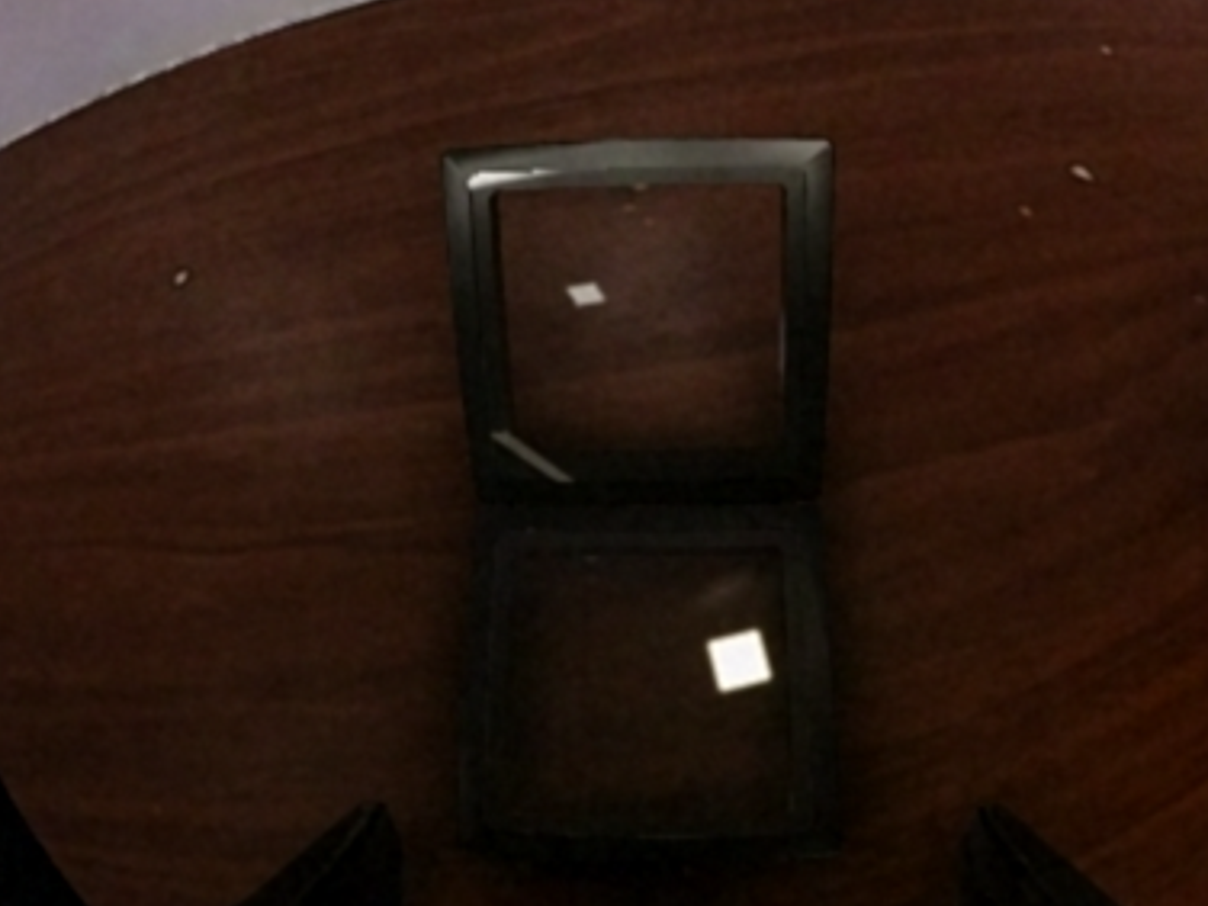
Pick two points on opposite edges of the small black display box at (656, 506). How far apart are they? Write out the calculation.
True size ≈ 6.8 cm
Edges: (475, 509), (818, 505)
Size in pixels = sqrt((818 - 475)^2 + (509 - 505)^2) = 343 px
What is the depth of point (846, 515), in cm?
14.4
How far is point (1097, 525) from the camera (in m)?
0.140
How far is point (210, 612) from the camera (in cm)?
13.1
